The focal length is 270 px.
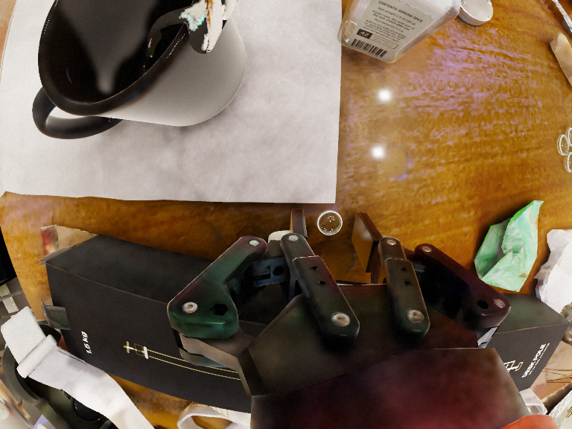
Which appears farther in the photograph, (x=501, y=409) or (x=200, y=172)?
(x=200, y=172)

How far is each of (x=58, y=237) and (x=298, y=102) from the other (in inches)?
9.49

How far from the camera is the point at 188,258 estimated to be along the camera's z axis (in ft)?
0.601

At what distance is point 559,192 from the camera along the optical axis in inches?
6.85

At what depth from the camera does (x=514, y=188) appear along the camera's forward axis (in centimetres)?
17.5

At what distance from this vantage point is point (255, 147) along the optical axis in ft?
0.544

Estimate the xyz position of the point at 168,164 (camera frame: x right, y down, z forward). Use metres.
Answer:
(-0.081, -0.035, 0.172)

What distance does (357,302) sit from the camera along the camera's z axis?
9.1 centimetres

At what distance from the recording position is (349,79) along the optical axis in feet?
0.524

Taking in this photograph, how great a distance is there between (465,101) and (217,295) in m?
0.208

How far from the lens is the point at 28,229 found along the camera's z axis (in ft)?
0.621

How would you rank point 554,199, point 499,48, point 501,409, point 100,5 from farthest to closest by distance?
1. point 554,199
2. point 499,48
3. point 100,5
4. point 501,409

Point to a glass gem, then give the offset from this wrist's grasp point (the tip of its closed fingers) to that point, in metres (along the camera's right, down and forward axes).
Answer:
(333,225), offset (0.004, 0.002, 0.002)

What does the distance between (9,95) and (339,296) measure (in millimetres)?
349

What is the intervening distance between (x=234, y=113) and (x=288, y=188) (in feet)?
0.198

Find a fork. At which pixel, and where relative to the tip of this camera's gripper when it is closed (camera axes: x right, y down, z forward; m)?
(205, 33), offset (-0.046, -0.049, -0.122)

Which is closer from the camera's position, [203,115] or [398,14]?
[398,14]

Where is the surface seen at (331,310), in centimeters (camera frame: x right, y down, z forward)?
(1.4, 2.9, 7.9)

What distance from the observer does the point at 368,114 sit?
0.165 meters
